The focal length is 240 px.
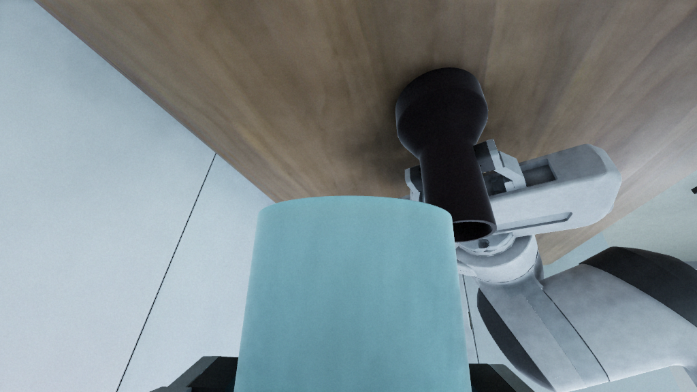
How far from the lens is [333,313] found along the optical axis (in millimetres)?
47

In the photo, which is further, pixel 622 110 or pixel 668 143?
pixel 668 143

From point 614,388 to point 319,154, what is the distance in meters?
0.858

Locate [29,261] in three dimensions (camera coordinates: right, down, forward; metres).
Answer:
(-0.288, 0.059, 0.217)

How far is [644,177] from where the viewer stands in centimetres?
31.8

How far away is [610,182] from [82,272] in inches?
18.79

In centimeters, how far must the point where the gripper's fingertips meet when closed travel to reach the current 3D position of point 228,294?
42.8

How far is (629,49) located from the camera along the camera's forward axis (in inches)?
7.22

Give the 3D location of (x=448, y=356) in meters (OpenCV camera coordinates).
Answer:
(0.021, 0.034, 0.050)

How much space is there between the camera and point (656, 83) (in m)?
0.206

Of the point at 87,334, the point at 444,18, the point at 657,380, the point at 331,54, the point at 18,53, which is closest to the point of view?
the point at 444,18

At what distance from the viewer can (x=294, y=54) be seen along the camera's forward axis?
0.656 ft

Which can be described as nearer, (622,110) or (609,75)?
(609,75)

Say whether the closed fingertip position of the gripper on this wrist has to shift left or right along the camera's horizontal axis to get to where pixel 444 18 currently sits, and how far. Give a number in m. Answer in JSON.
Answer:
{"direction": "right", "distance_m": 0.068}

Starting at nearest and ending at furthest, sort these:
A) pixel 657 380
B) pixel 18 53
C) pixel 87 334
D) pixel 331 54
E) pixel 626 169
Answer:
pixel 331 54 → pixel 18 53 → pixel 87 334 → pixel 626 169 → pixel 657 380

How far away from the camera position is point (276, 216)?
0.194ft

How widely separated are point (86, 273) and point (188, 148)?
8.19 inches

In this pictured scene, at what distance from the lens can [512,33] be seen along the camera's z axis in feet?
0.585

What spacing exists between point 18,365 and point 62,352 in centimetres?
2.8

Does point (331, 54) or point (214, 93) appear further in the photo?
point (214, 93)

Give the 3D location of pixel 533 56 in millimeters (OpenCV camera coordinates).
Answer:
(148, -111, 192)

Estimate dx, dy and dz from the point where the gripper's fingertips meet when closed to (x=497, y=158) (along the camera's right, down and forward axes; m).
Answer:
(0.108, -0.086, 0.100)

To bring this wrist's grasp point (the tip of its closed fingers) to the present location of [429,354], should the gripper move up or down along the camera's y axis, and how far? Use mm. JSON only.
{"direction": "up", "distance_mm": 27}

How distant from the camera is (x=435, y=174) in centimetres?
17.9

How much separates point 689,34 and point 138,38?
417mm

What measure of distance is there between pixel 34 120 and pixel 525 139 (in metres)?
0.498

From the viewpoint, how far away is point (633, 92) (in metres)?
0.214
